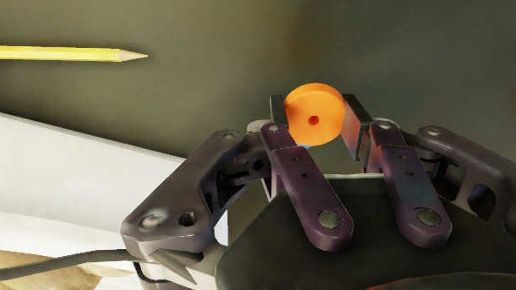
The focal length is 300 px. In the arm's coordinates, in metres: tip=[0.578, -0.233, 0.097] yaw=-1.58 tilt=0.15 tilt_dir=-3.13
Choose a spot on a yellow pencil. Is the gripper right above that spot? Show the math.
Yellow pencil: at (110, 55)
Going straight down, the gripper lands at: (304, 80)
Offset right in the picture: about -0.116 m
Offset up in the picture: about 0.022 m
Picture right, in the arm's axes = (cos(yaw), sin(yaw)) = (cos(-1.58), sin(-1.58)) = (-0.009, -1.000)
Picture up, in the arm's axes = (-sin(yaw), cos(yaw)) = (1.000, -0.009)
Move = offset right * picture right + offset up * picture up = -0.116 * (-0.009, -1.000) + 0.022 * (1.000, -0.009) = (0.023, 0.116) m
New position = tip + move = (0.578, -0.233) + (0.023, 0.116) = (0.601, -0.117) m
Length of the move = sqrt(0.023^2 + 0.116^2) = 0.118 m
Lined up (within 0.02 m)? 0.118 >= 0.02, so no
